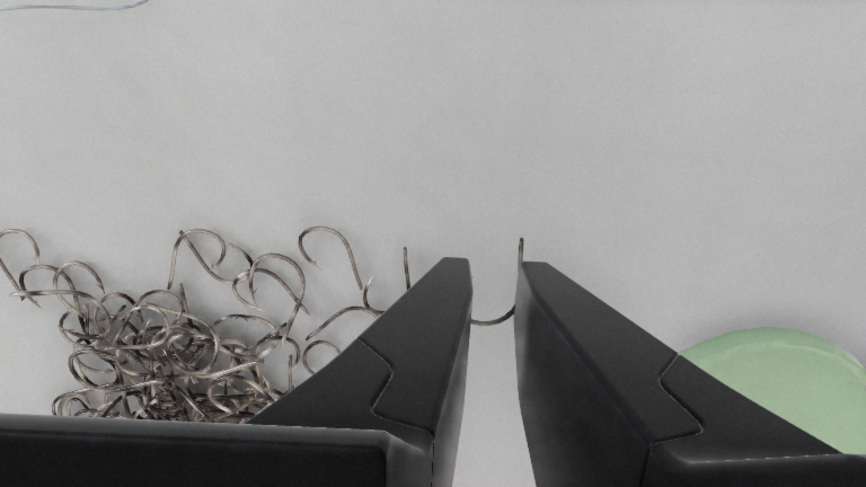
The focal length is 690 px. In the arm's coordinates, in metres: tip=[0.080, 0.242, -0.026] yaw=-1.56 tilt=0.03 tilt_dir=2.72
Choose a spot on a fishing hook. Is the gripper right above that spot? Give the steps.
Fishing hook: pixel (49, 292)
Going straight down, the gripper lands at: (479, 209)
Error right in the picture ≈ -0.083 m
Error up in the picture ≈ -0.019 m
Picture right, in the arm's axes = (cos(yaw), sin(yaw)) = (cos(-1.56), sin(-1.56)) = (0.011, -1.000)
Picture up, in the arm's axes = (-sin(yaw), cos(yaw)) = (1.000, 0.011)
Move = error right × picture right + error up × picture up = -0.083 × (0.011, -1.000) + (-0.019) × (1.000, 0.011) = (-0.020, 0.083) m
Target = tip + move = (0.080, 0.242) + (-0.020, 0.083) = (0.060, 0.325) m
Length of the move = √((-0.020)² + 0.083²) = 0.085 m
Lined up (within 0.02 m)? 0.085 ≥ 0.02, so no
